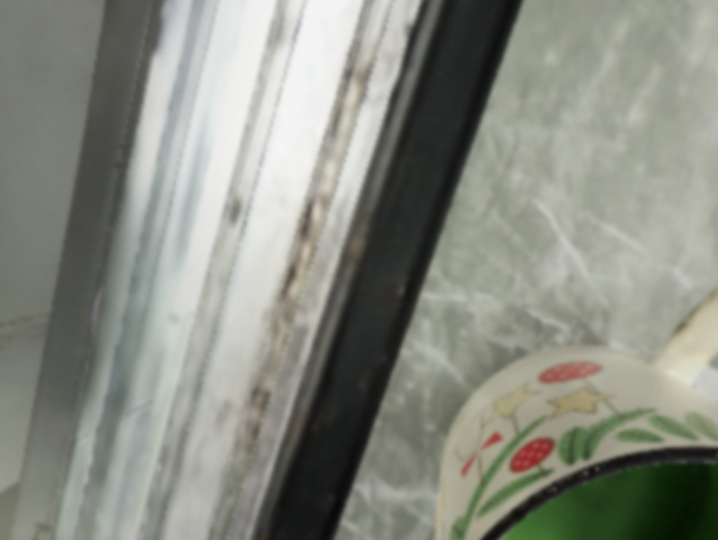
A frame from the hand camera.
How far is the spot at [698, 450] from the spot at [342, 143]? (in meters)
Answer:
0.189 m
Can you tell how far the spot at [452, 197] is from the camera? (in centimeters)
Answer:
25.1 cm
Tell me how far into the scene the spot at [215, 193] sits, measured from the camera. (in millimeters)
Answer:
254 mm
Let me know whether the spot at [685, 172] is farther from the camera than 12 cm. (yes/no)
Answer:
Yes
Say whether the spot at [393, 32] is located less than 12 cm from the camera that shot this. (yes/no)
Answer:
No
